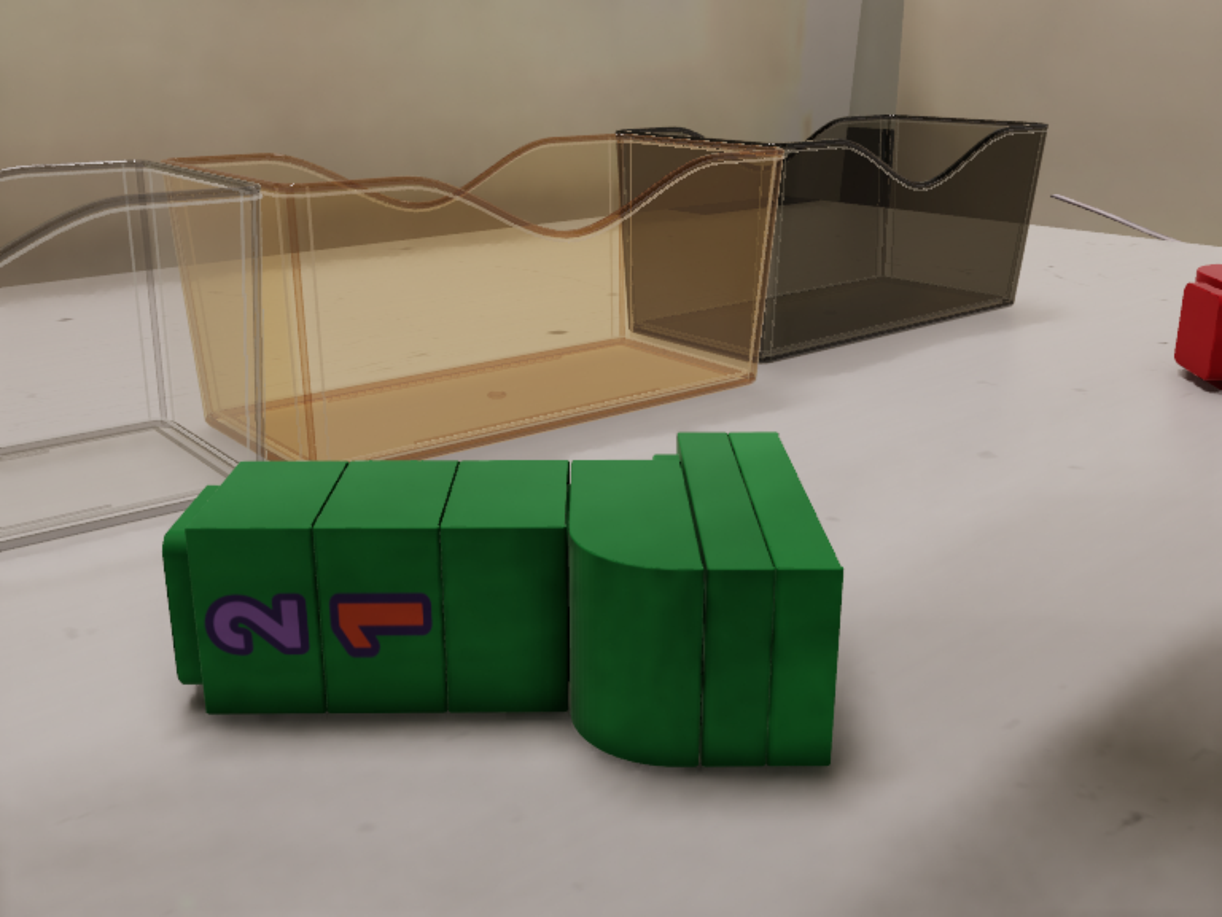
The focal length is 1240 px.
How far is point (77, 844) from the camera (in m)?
0.165
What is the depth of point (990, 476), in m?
0.306
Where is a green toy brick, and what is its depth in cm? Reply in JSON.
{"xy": [389, 669], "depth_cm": 19.4}
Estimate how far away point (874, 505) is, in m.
0.287
